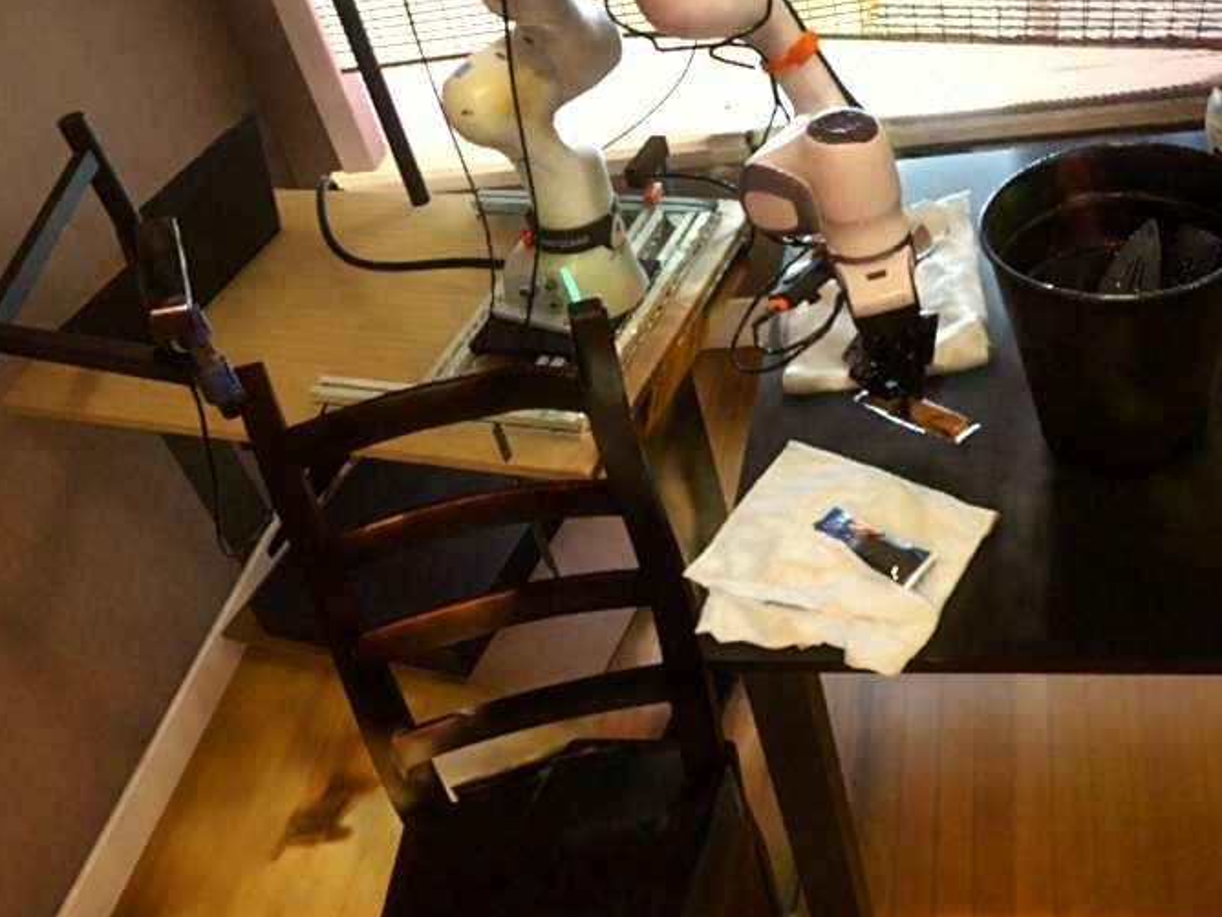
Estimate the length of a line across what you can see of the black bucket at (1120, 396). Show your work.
Actual span ≈ 34.2 cm
Opposite edges: (1052, 452), (1151, 141)
Span in the image = √((1151 − 1052)² + (452 − 141)²) = 326 px
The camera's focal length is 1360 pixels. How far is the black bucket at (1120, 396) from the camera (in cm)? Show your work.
Distance = focal length × actual span / span in the image = 1360 × 34.2 / 326 = 142.7 cm
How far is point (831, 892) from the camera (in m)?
1.788
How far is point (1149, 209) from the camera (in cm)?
145.5
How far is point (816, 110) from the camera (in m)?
1.443
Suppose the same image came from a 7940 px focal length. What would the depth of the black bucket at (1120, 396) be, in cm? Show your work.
Distance = focal length × actual span / span in the image = 7940 × 34.2 / 326 = 833.0 cm
